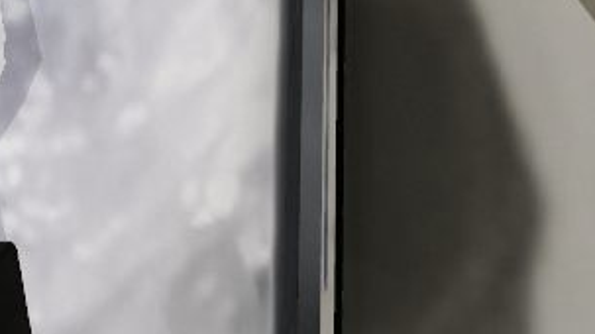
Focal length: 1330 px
> How far is pixel (162, 6) from me, looking through this camera in m?
0.231 m
> Relative to the camera, is pixel (120, 124) nearer than pixel (397, 278)?
yes
> Estimate, in the real 3D scene, the distance from pixel (397, 278) to pixel (162, 6). [m]
0.115 m
> Okay, how far behind pixel (305, 317) does pixel (358, 75) sit in m?
0.185 m
